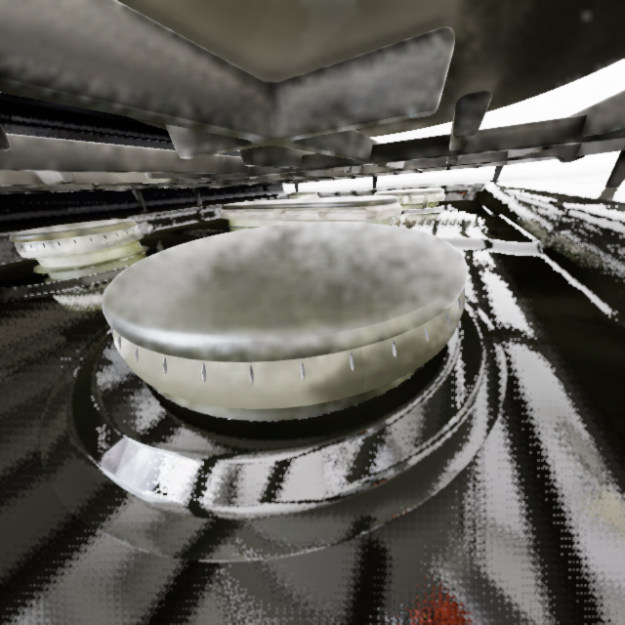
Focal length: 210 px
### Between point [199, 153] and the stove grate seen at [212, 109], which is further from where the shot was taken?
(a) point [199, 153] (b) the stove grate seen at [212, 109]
a

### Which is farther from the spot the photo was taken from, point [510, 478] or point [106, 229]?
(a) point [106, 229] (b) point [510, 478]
a

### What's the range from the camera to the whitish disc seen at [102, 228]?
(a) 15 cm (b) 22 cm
a

